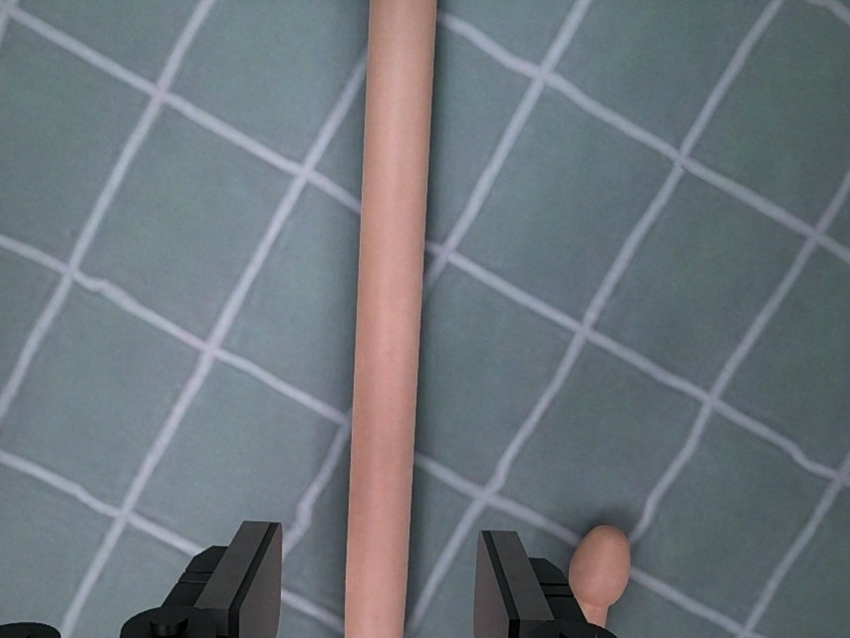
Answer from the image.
1. How much more must the gripper move forward for its fingers to be level with the wooden drumstick at (392,301)? Roughly is fine. Answer in a sentence.
In the gripper's forward direction, the gap from the tips to the wooden drumstick at (392,301) measures 4 cm.
2. Tell me which way, left or right, the TCP should go for the surface at (703,254). Answer in a sentence.
Relative to the gripper, the surface at (703,254) is on the right.
3. Which horizontal and vertical shift centers the end effector on the wooden drumstick at (392,301)? Roughly is fine. Answer in a sentence.
For a straight-on approach to the wooden drumstick at (392,301), shift the end effector 0 cm to the right and 5 cm up.
4. Approach-axis distance from fingertips to the surface at (413,97), please. Roughly is fine. Answer in a sentence.
Along where the gripper points, the separation between its tips and the surface at (413,97) is 4 cm.
5. what is distance of the surface at (386,311) to the camera
Roughly is fine. Answer in a sentence.
Judging by eye, the surface at (386,311) is 18 cm from the camera.
6. am I lined up on the surface at (413,97) to within 4 cm
Return a boolean.
false
7. Measured only along the gripper's pointing direction, how far away from the fingertips is the surface at (703,254)? Roughly is fine. Answer in a sentence.
The approach depth from the fingertips to the surface at (703,254) is about 6 cm.
